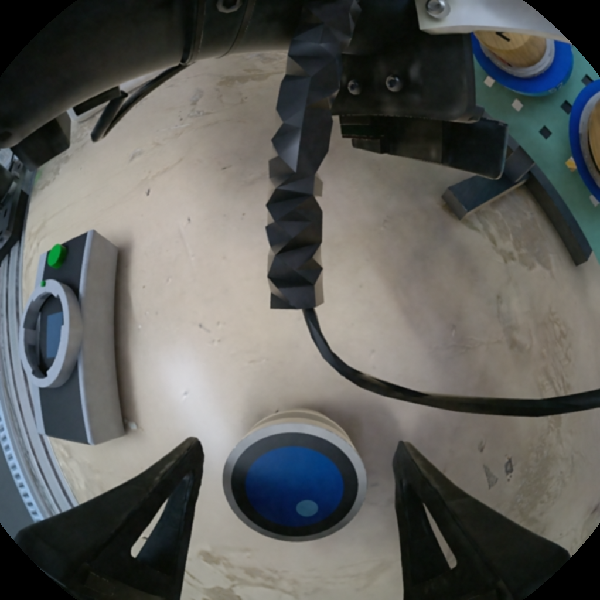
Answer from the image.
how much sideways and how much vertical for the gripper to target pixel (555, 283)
right 208 mm, then up 53 mm

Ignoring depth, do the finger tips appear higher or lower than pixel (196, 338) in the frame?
lower

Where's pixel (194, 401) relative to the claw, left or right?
left

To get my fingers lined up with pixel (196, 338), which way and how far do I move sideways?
left 60 mm

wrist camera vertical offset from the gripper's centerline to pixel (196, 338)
up 21 mm

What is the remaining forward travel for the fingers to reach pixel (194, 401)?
38 mm

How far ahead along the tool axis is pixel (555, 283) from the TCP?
81 mm

